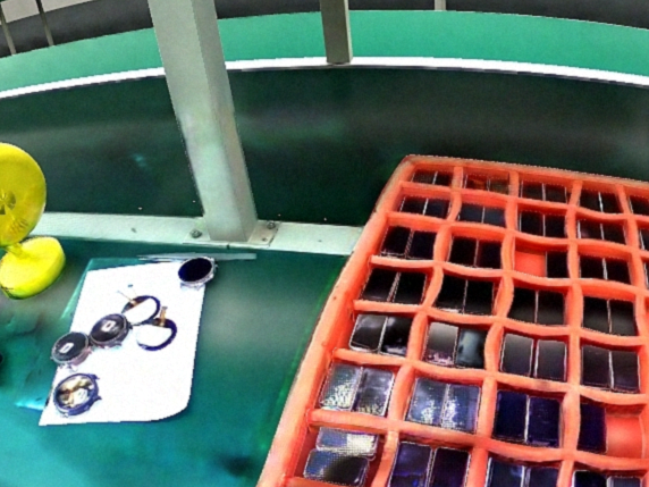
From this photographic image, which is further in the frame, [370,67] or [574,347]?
[370,67]

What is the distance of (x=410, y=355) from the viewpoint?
409 mm

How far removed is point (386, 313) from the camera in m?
0.45

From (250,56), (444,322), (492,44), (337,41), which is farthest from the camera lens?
(250,56)

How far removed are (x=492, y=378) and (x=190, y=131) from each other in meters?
0.36

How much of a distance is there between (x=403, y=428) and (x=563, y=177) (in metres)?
0.36

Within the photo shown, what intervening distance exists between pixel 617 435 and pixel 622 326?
4.10 inches

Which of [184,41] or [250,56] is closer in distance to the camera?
[184,41]

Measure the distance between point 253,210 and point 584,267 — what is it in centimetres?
35.7

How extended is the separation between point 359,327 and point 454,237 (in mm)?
145

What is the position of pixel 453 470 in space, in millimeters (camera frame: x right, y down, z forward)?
(87, 154, 337)

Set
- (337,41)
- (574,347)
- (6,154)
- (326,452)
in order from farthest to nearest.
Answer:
(337,41) → (6,154) → (574,347) → (326,452)

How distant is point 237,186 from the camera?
55.8 cm

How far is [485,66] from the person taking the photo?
36.78 inches

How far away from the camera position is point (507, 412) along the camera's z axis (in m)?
0.37

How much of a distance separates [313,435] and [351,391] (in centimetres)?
4.4

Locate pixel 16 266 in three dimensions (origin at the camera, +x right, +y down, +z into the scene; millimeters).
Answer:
(-372, 21, 580)

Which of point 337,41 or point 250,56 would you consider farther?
point 250,56

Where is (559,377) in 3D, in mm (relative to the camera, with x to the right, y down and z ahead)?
(182, 102, 381)

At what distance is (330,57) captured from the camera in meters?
1.00

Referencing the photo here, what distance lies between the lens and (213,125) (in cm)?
50.8

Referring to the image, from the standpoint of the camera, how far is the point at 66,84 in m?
1.18

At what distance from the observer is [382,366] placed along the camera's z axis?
40.9 cm
